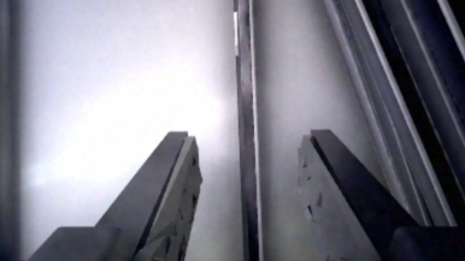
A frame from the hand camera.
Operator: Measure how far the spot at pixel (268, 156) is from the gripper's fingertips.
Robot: 0.8 inches
